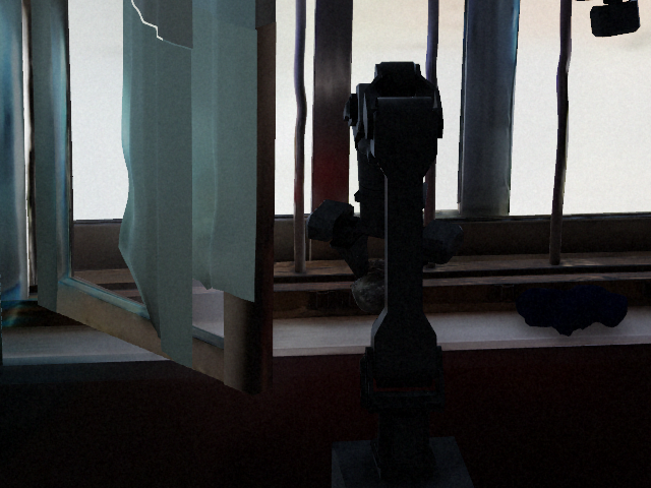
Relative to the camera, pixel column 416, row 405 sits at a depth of 3.07 m.
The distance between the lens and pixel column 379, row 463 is 3.08 m.
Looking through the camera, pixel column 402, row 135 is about 3.03 m away.
